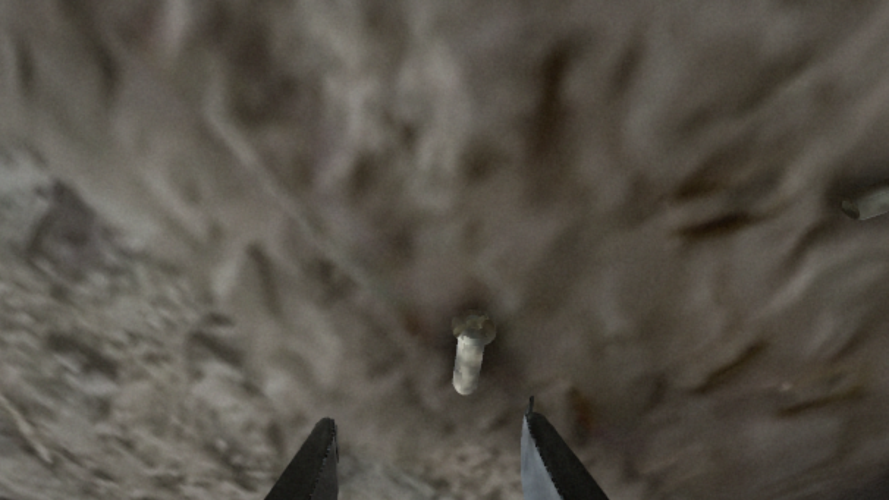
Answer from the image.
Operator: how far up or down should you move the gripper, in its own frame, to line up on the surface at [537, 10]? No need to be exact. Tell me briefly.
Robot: It's 0.09 metres up in the gripper's frame.
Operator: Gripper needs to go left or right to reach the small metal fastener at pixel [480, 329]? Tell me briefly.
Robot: Easy: right.
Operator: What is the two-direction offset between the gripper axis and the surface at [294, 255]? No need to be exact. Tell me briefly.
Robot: Shift 0.03 metres left and 0.04 metres up.
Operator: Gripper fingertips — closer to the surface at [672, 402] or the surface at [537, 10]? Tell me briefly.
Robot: Nearer: the surface at [672, 402]
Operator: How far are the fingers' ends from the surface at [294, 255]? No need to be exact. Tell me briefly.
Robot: Distance is 0.05 metres.
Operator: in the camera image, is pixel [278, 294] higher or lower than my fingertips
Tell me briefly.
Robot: In the camera image, pixel [278, 294] appears higher than the fingertips.
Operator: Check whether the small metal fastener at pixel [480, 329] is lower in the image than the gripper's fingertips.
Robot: No.
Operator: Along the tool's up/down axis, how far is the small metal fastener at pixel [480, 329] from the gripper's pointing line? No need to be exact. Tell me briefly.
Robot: Shift 0.02 metres up to line up.
